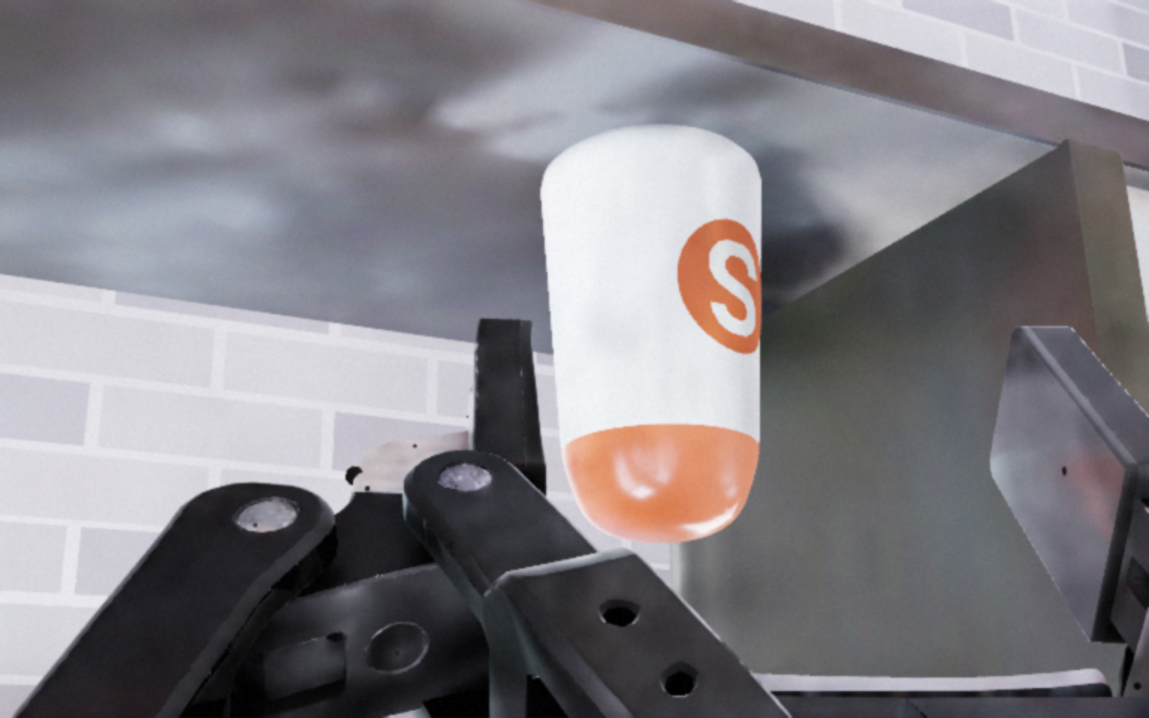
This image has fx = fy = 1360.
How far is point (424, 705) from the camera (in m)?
0.127
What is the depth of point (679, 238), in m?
0.196
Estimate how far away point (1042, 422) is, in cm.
15.8
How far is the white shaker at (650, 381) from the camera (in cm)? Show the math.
Physical size: about 6.1 cm
Edges: (650, 124), (650, 542)
Size in pixels = 542 - 124 = 418 px
Depth = focal length * physical size / size in pixels = 1360 * 6.1 / 418 = 19.8 cm
